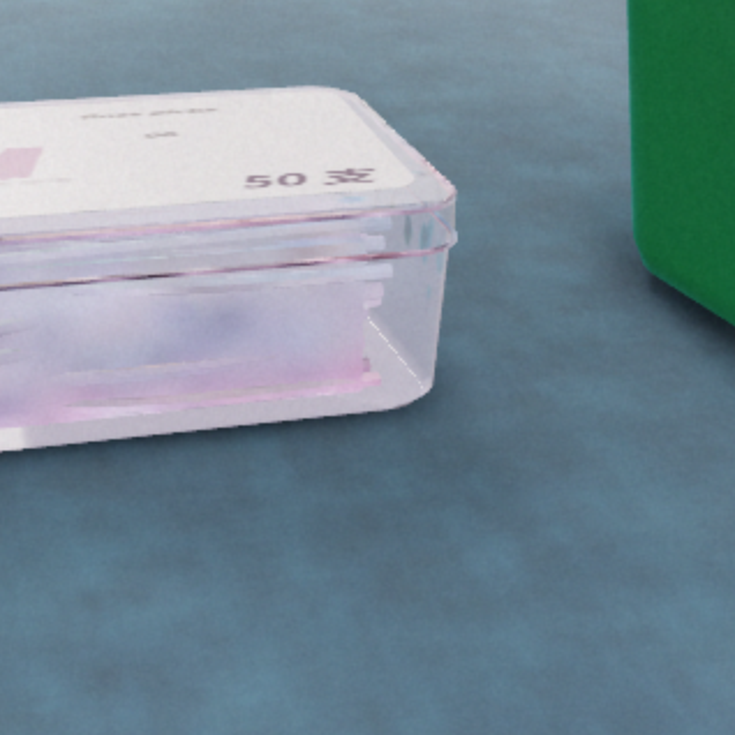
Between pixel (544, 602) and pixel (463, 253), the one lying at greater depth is pixel (463, 253).
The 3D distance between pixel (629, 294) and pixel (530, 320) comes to 2.1 cm.
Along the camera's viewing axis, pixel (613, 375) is 26.4 cm out.
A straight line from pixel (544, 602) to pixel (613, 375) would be 6.3 cm long.
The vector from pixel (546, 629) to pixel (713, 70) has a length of 9.8 cm.
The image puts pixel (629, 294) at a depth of 29.1 cm.
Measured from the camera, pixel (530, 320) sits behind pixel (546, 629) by 7.7 cm.
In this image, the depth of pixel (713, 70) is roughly 26.1 cm.
